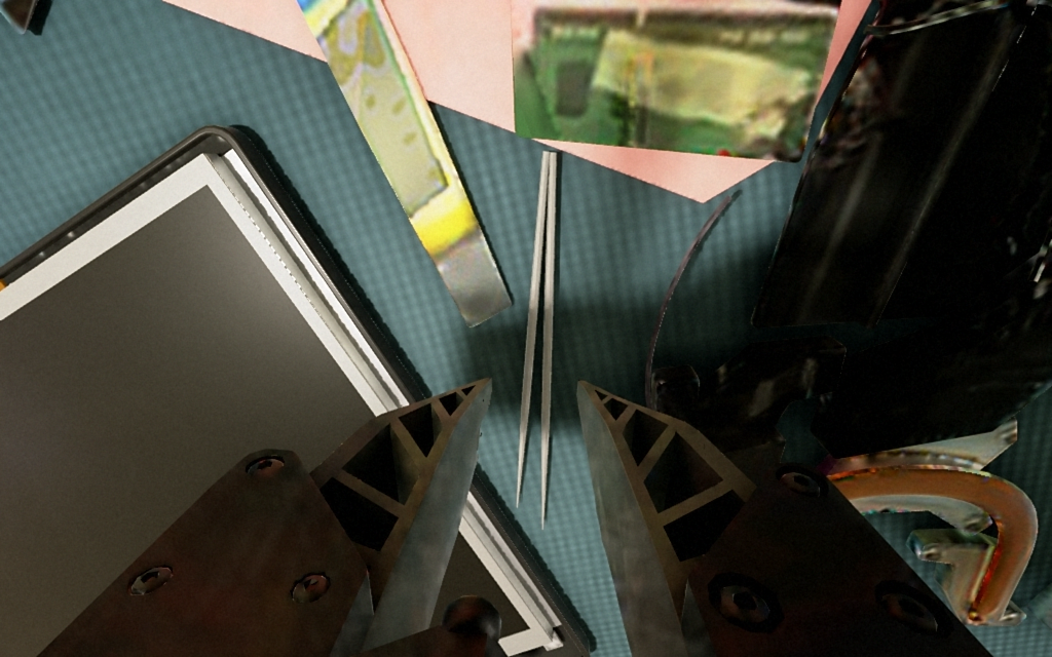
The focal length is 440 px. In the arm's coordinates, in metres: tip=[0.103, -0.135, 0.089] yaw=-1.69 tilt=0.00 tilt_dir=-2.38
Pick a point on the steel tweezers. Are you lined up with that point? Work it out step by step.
Steel tweezers: pixel (549, 158)
Going straight down, the gripper lands at: (535, 360)
Offset right in the image ~ 0.002 m
Offset up in the image ~ 0.059 m
Image right, in the arm's axes = (cos(yaw), sin(yaw)) = (cos(-1.69), sin(-1.69)) = (-0.119, -0.993)
Image up, in the arm's axes = (-sin(yaw), cos(yaw)) = (0.993, -0.119)
Move = offset right * image right + offset up * image up = 0.002 * (-0.119, -0.993) + 0.059 * (0.993, -0.119) = (0.058, -0.009) m
Goal = tip + move = (0.103, -0.135) + (0.058, -0.009) = (0.161, -0.144) m
Length of the move = sqrt(0.058**2 + (-0.009)**2) = 0.059 m
Lined up (within 0.02 m)? 0.059 >= 0.02, so no
